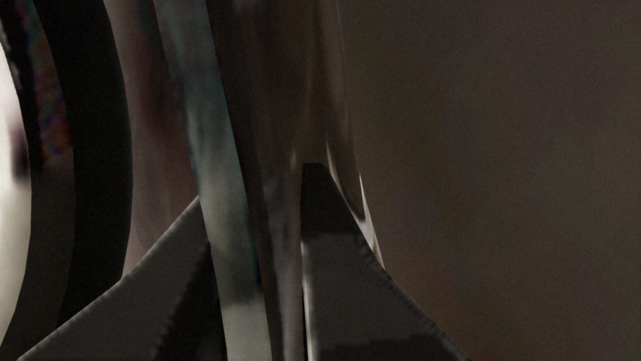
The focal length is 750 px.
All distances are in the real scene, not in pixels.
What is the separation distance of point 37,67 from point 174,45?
272 mm

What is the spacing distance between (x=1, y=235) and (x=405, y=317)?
33.5 centimetres

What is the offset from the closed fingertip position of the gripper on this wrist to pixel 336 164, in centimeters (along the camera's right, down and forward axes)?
(1.1, -0.6, 3.1)

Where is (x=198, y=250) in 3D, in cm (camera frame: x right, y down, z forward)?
(-1.4, 0.8, 8.5)

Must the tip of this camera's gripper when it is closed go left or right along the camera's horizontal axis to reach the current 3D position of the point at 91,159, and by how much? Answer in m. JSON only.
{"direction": "left", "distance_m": 0.099}

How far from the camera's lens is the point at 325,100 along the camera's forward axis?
0.134 m

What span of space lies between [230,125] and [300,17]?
0.045 meters

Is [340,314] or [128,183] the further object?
[128,183]

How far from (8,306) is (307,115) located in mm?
294

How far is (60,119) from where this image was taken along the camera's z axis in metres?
0.338

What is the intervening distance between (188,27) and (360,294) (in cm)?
3.3

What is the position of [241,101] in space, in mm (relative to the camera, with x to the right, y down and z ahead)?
(-9, -9, 82)

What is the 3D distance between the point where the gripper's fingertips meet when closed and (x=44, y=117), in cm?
25.4

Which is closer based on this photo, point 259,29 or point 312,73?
point 259,29

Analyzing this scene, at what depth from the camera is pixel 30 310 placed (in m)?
0.367

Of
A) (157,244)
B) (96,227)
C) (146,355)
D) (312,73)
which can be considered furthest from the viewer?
(96,227)

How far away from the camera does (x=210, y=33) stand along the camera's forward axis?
2.99 inches

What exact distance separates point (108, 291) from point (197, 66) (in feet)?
0.082

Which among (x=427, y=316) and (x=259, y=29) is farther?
(x=259, y=29)

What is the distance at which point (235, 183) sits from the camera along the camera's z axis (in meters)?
0.080

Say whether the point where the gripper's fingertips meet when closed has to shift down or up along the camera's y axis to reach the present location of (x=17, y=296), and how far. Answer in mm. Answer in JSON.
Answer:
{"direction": "down", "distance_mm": 53}

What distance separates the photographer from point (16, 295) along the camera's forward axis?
0.366 metres

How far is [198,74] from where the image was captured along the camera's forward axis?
0.079 metres

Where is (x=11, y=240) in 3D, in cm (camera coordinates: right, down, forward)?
(-14.7, 2.8, 35.7)

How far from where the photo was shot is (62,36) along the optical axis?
1.072ft

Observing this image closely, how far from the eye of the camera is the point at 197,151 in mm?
84

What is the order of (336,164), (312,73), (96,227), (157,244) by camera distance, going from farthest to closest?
(96,227), (336,164), (312,73), (157,244)
